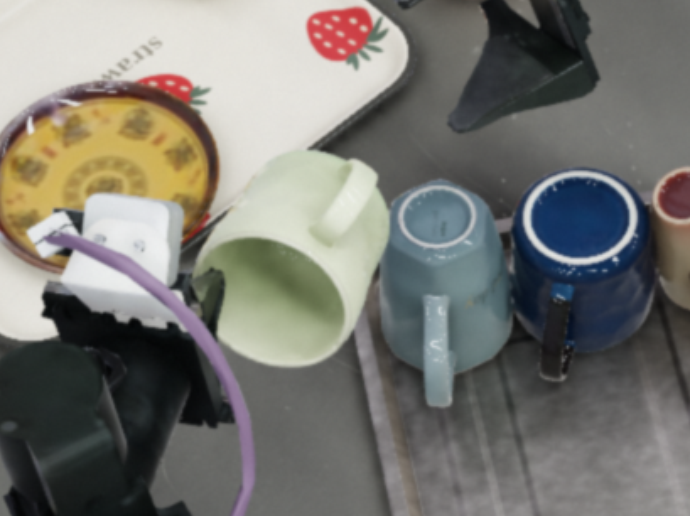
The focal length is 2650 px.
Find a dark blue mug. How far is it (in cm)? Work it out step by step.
Position in the image: (571, 247)
Endpoints: (570, 169), (590, 352)
Size in pixels = sqrt((590 - 570)**2 + (352 - 169)**2) = 184 px
Real size ~ 11.6 cm
Depth = focal length * real size / size in pixels = 2650 * 11.6 / 184 = 167.1 cm
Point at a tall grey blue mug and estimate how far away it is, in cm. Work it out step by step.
Position in the image: (432, 243)
Endpoints: (446, 180), (446, 406)
Size in pixels = 406 - 180 = 226 px
Real size ~ 13.7 cm
Depth = focal length * real size / size in pixels = 2650 * 13.7 / 226 = 160.6 cm
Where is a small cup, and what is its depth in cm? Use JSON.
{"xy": [685, 223], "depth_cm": 160.0}
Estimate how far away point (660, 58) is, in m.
1.785
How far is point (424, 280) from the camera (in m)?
1.582
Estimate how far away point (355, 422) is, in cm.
164.5
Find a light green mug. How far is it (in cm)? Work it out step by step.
Position in the image: (302, 306)
Endpoints: (250, 359), (329, 153)
Size in pixels = sqrt((329 - 250)**2 + (359 - 153)**2) = 221 px
Real size ~ 11.8 cm
Depth = focal length * real size / size in pixels = 2650 * 11.8 / 221 = 141.5 cm
